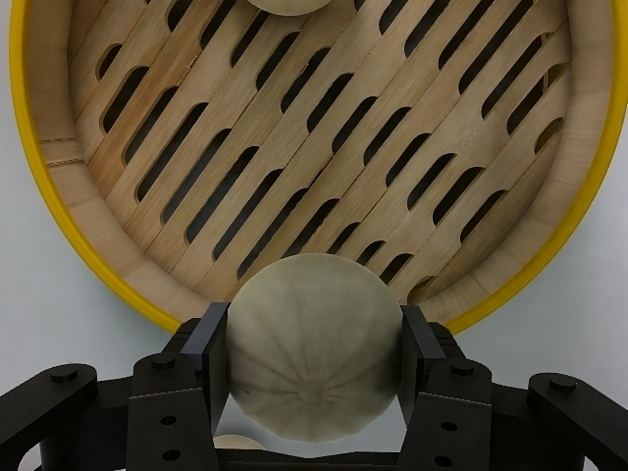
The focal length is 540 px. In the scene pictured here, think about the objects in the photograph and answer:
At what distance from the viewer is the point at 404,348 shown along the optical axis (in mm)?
135

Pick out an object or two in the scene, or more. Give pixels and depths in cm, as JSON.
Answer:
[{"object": "yellow rimmed bamboo steamer basket", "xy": [136, 253], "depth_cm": 23.6}]

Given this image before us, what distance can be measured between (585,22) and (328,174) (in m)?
0.114

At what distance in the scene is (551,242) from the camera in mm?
195

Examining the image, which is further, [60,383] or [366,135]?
[366,135]

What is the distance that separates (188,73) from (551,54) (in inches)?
5.87

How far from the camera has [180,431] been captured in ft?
0.264

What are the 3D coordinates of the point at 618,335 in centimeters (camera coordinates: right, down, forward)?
(15.5, 5.1, 27.3)

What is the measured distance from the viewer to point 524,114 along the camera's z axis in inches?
9.86

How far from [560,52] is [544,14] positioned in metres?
0.017

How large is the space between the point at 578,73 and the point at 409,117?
2.68 inches

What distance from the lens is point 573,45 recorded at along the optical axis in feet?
0.709

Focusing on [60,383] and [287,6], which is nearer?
[60,383]

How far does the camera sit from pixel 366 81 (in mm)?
222

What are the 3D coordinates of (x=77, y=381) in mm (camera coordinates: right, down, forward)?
(-46, 28, 105)

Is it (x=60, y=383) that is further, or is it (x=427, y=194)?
(x=427, y=194)

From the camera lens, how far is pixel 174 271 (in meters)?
0.243

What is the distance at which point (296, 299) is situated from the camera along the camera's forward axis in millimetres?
131
